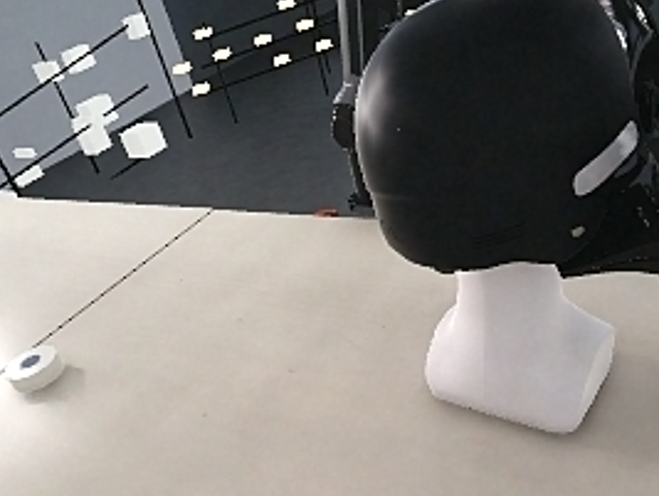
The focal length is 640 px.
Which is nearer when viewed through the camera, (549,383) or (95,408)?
(549,383)

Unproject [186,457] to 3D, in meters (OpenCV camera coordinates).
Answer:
(-0.155, 0.228, 0.671)

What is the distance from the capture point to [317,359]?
0.769 metres

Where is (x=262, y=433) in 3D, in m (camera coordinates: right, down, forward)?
(-0.072, 0.202, 0.677)

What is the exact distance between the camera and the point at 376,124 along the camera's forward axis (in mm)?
467

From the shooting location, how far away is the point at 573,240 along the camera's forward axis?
457mm

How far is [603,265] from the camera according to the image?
460 mm

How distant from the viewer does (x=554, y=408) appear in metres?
0.566

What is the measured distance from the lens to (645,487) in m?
0.507

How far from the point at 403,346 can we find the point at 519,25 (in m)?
0.415

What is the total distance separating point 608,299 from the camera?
734 mm

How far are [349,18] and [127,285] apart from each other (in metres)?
0.546

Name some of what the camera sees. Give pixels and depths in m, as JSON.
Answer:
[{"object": "tape roll", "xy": [30, 366], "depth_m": 0.895}, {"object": "black helmet", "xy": [524, 48], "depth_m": 0.419}]

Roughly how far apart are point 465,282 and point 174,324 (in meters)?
0.499

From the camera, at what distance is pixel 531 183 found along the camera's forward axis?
42.9cm

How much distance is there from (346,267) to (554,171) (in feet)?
1.764

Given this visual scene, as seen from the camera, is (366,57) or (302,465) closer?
(302,465)

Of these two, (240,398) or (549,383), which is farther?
(240,398)
